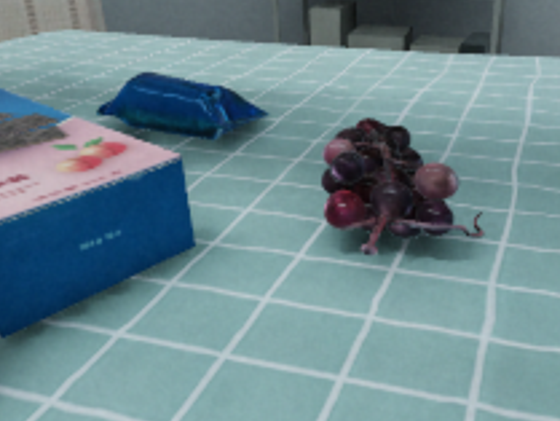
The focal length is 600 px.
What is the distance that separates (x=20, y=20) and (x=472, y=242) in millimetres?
990

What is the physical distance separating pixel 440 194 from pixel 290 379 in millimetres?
117

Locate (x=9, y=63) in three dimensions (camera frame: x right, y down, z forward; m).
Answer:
(-0.289, -0.163, 0.709)

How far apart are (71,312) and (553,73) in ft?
1.694

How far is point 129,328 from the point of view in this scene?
262 mm

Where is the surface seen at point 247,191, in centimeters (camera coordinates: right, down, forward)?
(-1.6, -1.2, 37.5)

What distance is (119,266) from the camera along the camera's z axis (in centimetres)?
28.8

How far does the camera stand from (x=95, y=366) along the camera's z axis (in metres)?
0.242

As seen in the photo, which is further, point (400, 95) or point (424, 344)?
point (400, 95)

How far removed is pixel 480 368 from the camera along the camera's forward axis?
0.218 metres

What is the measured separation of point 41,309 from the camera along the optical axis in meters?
0.268

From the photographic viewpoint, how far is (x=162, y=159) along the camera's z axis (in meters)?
0.293

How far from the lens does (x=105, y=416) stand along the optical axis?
0.715 ft

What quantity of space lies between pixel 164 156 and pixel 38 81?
1.313 ft

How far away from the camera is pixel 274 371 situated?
9.02 inches

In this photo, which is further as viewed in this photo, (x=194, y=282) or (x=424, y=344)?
(x=194, y=282)

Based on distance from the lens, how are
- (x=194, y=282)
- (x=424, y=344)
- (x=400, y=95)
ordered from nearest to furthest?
(x=424, y=344) → (x=194, y=282) → (x=400, y=95)
